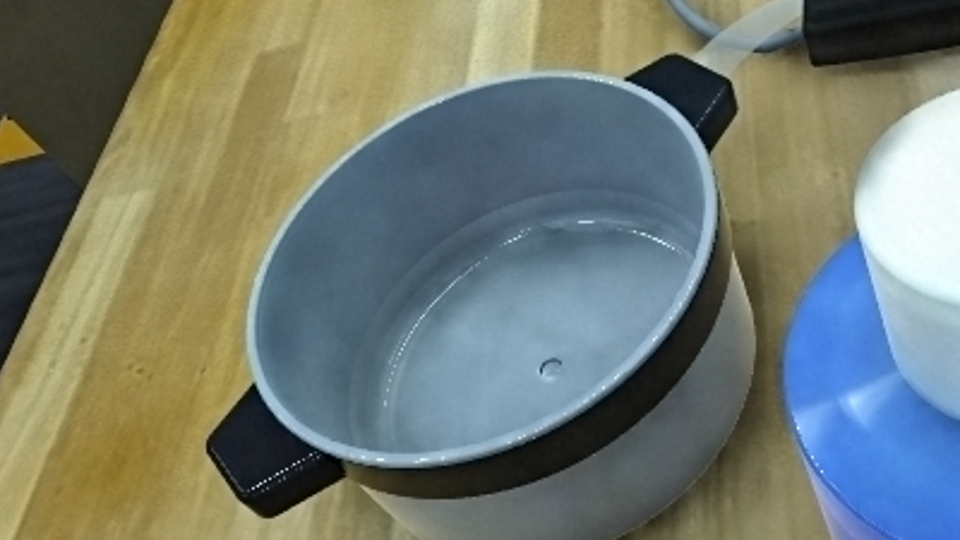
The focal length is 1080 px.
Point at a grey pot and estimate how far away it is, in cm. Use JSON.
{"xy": [555, 270], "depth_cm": 33.2}
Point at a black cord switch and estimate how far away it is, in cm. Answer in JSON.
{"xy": [918, 10], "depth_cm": 33.4}
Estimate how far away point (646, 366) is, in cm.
23.0
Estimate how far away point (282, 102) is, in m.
0.446
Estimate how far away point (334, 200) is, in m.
0.305
